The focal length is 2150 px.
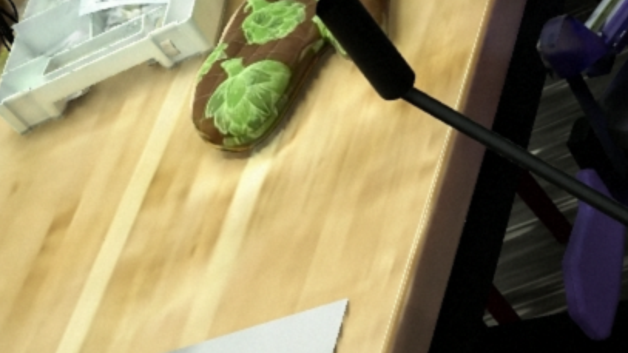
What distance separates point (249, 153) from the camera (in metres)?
1.737

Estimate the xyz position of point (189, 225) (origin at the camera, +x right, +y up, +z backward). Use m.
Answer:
(-0.099, -0.039, -1.714)

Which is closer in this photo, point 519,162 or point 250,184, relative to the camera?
point 519,162

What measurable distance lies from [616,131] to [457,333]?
0.858 ft

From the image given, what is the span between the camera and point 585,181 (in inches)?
68.73

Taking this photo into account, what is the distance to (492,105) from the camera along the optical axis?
165.1 cm

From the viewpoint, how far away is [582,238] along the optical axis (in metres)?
1.734

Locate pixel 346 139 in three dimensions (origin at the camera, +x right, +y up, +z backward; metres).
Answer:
(0.025, 0.029, -1.669)

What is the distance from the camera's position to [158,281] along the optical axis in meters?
1.684

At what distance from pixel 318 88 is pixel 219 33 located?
191 millimetres

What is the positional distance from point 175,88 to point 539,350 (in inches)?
31.54

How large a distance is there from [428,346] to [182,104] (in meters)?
0.441

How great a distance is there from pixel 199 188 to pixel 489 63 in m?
0.261

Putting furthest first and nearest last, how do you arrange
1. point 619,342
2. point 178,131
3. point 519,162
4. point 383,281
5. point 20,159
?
point 619,342 > point 20,159 > point 178,131 > point 383,281 > point 519,162

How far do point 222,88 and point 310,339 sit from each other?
0.311 meters

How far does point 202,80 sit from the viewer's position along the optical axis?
1782mm

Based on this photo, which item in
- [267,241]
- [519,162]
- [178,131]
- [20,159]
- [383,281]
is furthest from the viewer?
[20,159]

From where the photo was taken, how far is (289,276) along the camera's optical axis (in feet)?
5.204

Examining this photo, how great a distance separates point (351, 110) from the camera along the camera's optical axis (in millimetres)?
1695

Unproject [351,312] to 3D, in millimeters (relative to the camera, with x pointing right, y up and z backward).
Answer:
(26, -95, -1513)

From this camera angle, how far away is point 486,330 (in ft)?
8.392

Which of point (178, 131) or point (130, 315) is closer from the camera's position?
point (130, 315)

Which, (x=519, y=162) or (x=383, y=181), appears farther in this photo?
(x=383, y=181)
